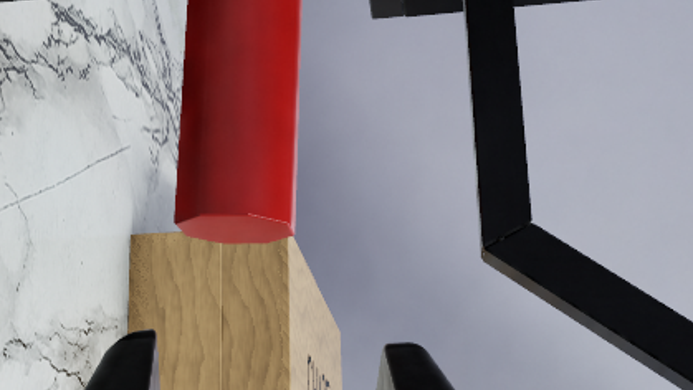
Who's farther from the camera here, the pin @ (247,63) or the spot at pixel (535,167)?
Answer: the spot at pixel (535,167)
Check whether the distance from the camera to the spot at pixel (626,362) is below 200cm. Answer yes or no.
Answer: yes
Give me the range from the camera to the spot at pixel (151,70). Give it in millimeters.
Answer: 422mm
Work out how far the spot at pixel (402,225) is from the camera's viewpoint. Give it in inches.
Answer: 31.0in
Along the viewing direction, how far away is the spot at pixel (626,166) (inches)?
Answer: 31.0in
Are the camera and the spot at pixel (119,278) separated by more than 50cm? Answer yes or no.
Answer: no
